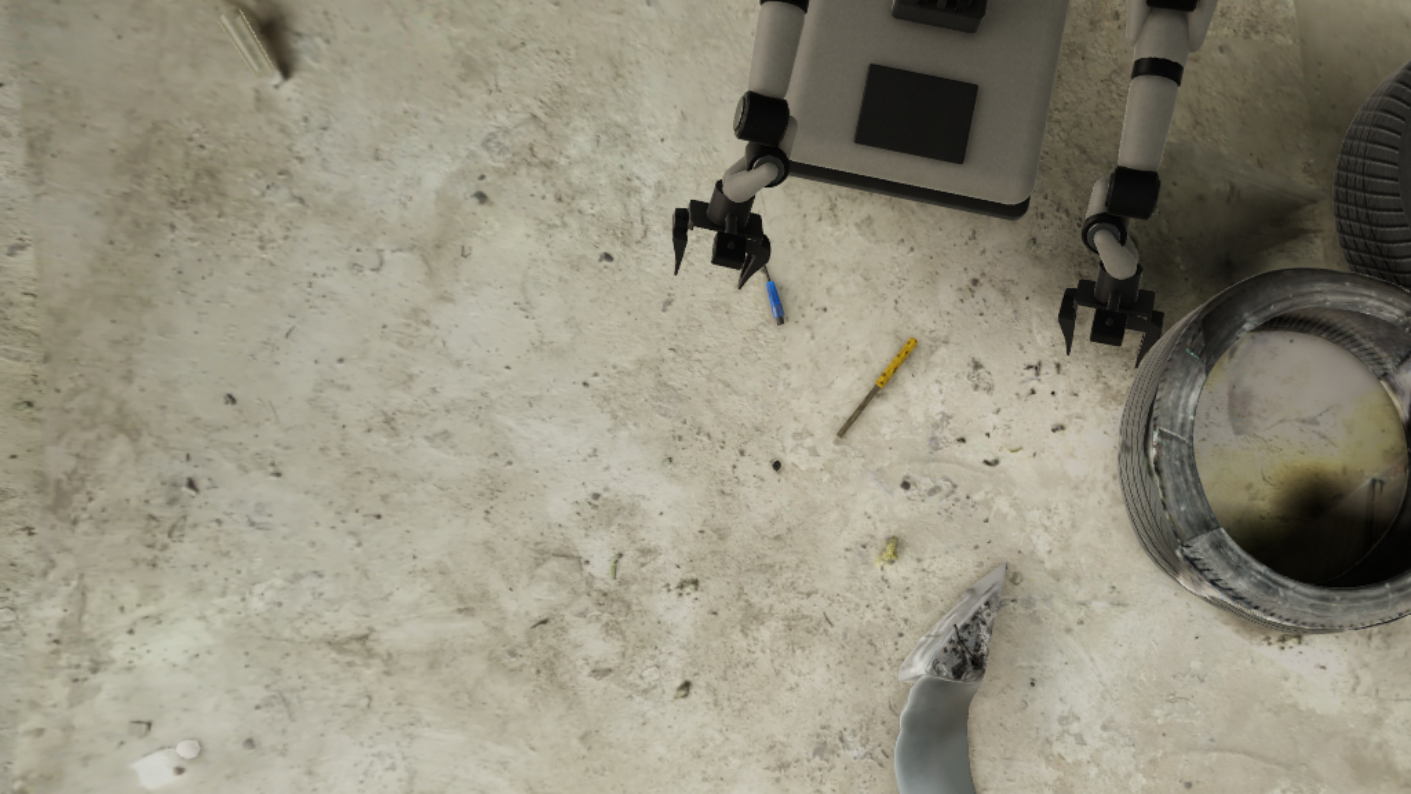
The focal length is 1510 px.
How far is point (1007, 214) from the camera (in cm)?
278.5
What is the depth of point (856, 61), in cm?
271.9
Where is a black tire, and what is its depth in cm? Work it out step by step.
Location: (1152, 437)
Endpoints: (1263, 272), (1263, 627)
Size in the image = 627 − 272 = 355 px
True size ≈ 60.6 cm
Distance from the camera = focal length × true size ÷ size in the image = 1510 × 60.6 ÷ 355 = 257.8 cm
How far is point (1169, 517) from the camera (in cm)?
256.6
